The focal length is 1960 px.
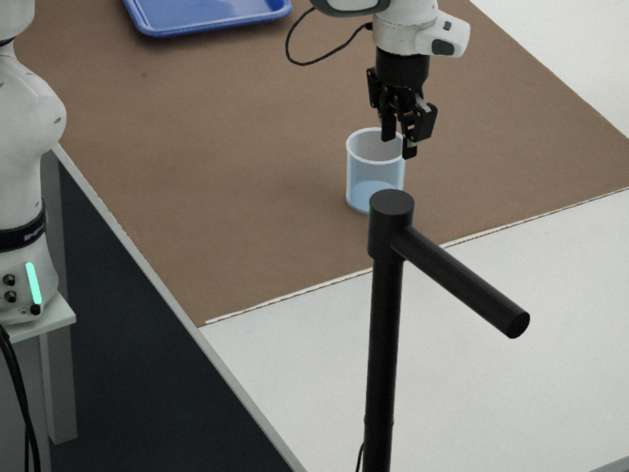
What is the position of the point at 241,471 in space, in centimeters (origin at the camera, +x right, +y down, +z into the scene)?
(-13.0, 41.9, 348.2)

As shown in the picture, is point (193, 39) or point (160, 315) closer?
point (193, 39)

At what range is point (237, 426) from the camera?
3.58 m

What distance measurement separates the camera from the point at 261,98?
3.08 m

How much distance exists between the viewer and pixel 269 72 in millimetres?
3138

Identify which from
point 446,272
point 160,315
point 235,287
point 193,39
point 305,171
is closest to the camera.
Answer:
point 446,272

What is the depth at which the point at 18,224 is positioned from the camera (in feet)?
9.03

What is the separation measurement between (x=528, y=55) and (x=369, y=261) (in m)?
0.62

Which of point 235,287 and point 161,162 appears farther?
point 161,162

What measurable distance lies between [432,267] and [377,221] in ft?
0.27

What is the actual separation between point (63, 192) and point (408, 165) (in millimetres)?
1372

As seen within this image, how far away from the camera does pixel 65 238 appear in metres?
4.01

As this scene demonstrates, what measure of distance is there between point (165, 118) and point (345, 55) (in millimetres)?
342

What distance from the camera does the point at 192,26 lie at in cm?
318.9

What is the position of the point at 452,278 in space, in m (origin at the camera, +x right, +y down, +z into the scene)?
(0.141, 0.043, 2.001)

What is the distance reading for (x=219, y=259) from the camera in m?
2.75

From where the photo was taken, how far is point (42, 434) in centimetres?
298.7

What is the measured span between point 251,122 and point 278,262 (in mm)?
353

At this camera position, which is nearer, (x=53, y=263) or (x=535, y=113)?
(x=535, y=113)

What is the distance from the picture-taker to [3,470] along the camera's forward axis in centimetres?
298.7

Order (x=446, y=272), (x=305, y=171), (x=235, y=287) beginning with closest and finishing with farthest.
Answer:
1. (x=446, y=272)
2. (x=235, y=287)
3. (x=305, y=171)

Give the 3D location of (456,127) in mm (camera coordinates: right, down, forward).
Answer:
(220, -168, 3025)

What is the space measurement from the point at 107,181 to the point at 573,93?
76.5 centimetres
